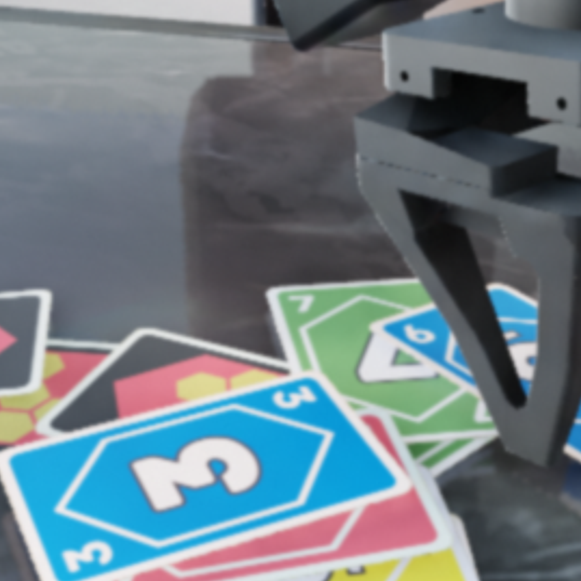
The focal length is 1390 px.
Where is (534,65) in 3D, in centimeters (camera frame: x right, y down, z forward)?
(4.9, -4.5, 27.8)

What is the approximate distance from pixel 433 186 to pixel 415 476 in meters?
0.07

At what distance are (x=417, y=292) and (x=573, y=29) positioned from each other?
5.37 inches

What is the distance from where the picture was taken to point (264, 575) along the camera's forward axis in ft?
1.00

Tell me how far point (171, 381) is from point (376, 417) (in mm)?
59

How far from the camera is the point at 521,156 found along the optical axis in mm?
289

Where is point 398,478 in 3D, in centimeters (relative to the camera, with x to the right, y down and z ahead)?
(2.5, 4.4, 32.8)

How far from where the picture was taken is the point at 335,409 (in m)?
0.35

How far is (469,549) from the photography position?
317mm

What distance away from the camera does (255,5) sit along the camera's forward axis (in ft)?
2.64

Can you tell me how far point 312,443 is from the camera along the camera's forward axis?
1.116ft

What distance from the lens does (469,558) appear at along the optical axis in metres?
0.32

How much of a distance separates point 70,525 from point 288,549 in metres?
0.05

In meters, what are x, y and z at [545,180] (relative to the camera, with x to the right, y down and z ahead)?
(0.054, -0.023, 0.293)

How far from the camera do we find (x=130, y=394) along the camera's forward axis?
371 mm

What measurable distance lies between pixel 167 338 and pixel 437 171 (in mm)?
125

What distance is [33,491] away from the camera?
32.7 cm
